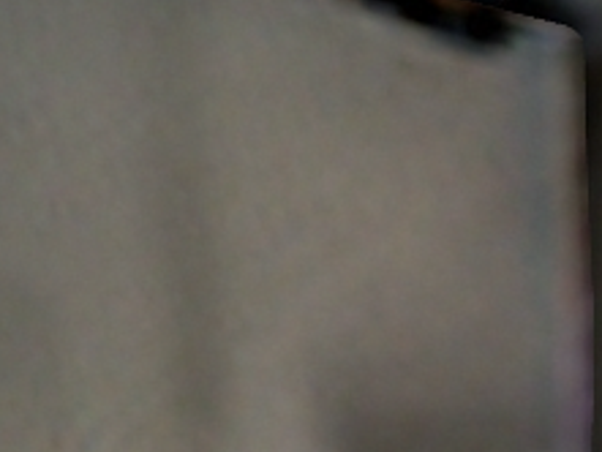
How much distance separates the camera from the spot at column 36, row 55 (centimetres)? -> Close to 17.3 centimetres.
What's the distance from my viewpoint to the spot at column 385, row 14 (centimetres)? -> It's roughly 14.6 centimetres from the lens.
Along the viewing direction, how far away is the spot at column 202, row 4 (centimetres)? -> Roughly 15.8 centimetres.
Tell me if the spot at column 311, row 322 is nearer to the camera than 30 centimetres. Yes or no? -> yes
Camera-to-spot at column 265, row 319 range (centimetres)? -> It's 16.3 centimetres away.
Tell me how far into the scene the spot at column 374, row 273 sits, measured from the camera. I need it in centimetres. -> The depth is 15.3 centimetres.
